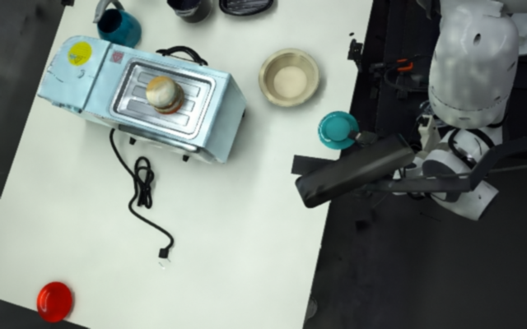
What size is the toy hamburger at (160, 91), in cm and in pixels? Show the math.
Physical span ~ 8.5 cm
Edges: (150, 81), (178, 109)
Span in the image = sqrt((178 - 150)**2 + (109 - 81)**2) = 40 px
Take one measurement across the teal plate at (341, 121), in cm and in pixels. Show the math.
Physical span ~ 10.0 cm
Edges: (338, 111), (338, 149)
Span in the image = 149 - 111 = 38 px
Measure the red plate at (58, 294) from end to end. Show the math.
Physical span ~ 10.0 cm
Edges: (54, 282), (54, 322)
Span in the image = 322 - 282 = 40 px
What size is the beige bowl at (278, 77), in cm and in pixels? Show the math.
Physical span ~ 15.6 cm
Edges: (267, 98), (310, 55)
Span in the image = sqrt((310 - 267)**2 + (98 - 55)**2) = 61 px
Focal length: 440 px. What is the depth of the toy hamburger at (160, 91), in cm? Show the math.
Depth = focal length * physical span / span in the image = 440 * 8.5 / 40 = 93.5 cm
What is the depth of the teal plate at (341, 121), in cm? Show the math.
Depth = focal length * physical span / span in the image = 440 * 10.0 / 38 = 115.8 cm
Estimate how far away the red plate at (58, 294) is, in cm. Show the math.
Depth = focal length * physical span / span in the image = 440 * 10.0 / 40 = 110.0 cm
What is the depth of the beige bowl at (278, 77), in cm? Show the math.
Depth = focal length * physical span / span in the image = 440 * 15.6 / 61 = 112.5 cm
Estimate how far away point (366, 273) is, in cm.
176.0
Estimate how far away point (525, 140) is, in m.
0.695
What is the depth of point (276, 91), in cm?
116.2
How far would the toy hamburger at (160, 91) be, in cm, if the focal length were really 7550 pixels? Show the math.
Depth = focal length * physical span / span in the image = 7550 * 8.5 / 40 = 1604.4 cm
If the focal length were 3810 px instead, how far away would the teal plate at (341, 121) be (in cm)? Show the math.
Depth = focal length * physical span / span in the image = 3810 * 10.0 / 38 = 1002.6 cm
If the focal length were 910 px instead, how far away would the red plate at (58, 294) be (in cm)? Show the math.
Depth = focal length * physical span / span in the image = 910 * 10.0 / 40 = 227.5 cm
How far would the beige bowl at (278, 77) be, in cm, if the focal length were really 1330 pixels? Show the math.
Depth = focal length * physical span / span in the image = 1330 * 15.6 / 61 = 340.1 cm
